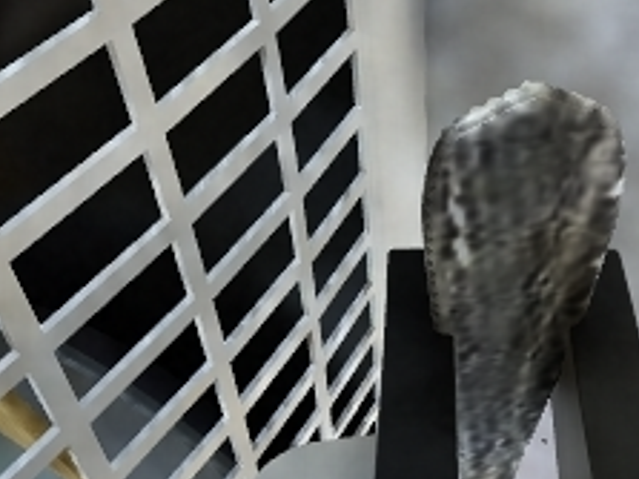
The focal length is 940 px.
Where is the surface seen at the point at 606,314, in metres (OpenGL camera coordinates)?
(0.030, -0.008, -0.096)

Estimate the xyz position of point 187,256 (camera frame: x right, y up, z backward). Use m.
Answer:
(-0.015, -0.002, -0.113)

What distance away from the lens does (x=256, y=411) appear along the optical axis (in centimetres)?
29.7

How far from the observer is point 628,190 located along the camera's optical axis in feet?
0.490

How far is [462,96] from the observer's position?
0.507 ft

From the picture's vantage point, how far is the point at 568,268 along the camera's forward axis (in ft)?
0.290

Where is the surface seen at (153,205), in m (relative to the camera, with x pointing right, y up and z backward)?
(-0.040, 0.009, -0.241)

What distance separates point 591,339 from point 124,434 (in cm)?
29.4

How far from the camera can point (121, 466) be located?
0.121 metres

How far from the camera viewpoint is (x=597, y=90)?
0.454ft

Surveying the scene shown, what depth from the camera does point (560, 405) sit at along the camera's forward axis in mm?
104

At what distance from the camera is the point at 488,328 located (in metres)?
0.095

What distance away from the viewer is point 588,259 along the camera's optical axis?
0.088 meters
